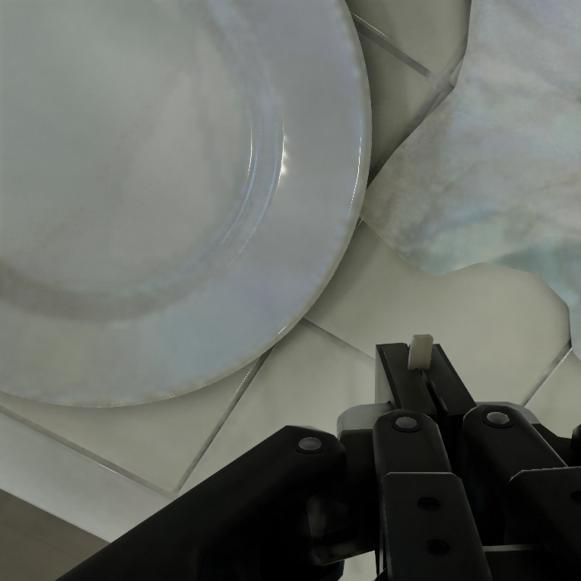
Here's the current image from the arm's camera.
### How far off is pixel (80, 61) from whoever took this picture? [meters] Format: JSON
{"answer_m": 0.250}

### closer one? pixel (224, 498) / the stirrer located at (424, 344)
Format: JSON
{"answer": "pixel (224, 498)"}

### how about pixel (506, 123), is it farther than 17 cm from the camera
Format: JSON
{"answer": true}

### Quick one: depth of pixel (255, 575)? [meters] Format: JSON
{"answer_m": 0.104}

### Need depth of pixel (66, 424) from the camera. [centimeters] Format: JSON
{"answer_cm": 30.2}

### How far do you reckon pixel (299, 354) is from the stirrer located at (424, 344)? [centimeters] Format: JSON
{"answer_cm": 15.1}

